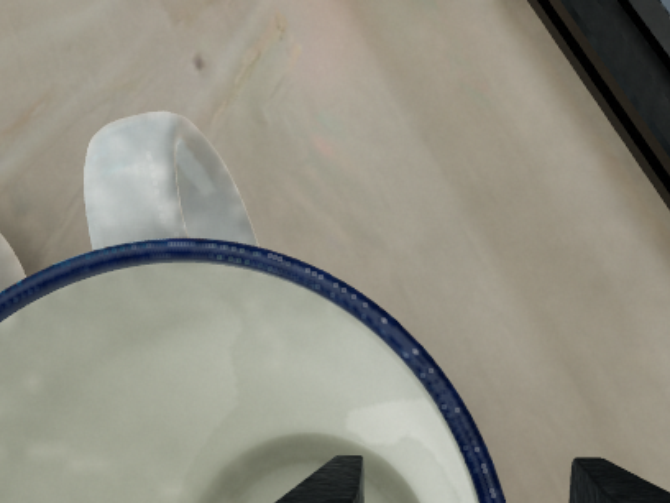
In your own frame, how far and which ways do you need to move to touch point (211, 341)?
0.039 metres to the left, 0.012 metres up, 0.027 metres forward
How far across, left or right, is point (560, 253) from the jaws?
0.033 metres to the right
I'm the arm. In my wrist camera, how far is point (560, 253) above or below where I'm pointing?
0.010 metres up
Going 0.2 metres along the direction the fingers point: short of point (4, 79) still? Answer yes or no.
no
